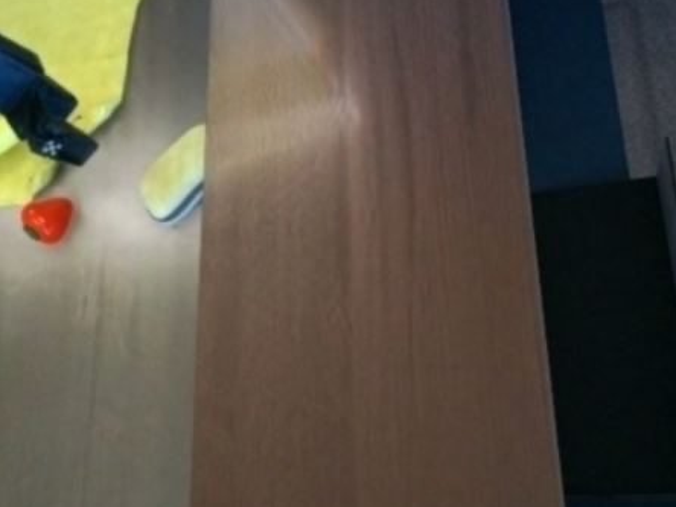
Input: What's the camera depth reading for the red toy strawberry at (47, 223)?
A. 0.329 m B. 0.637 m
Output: B.
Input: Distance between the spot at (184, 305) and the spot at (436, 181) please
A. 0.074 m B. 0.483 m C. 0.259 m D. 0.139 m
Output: C.
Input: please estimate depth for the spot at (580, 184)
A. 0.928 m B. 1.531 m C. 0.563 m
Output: C.
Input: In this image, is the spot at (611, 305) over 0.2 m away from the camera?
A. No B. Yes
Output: B.
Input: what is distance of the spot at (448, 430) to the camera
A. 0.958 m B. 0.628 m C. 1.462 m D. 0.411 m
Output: D.
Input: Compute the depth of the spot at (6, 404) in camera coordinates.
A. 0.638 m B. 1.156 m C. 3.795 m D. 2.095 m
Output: A.
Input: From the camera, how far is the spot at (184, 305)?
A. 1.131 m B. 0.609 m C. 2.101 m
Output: B.
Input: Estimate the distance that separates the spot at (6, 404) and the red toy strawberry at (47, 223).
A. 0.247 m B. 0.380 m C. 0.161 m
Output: C.
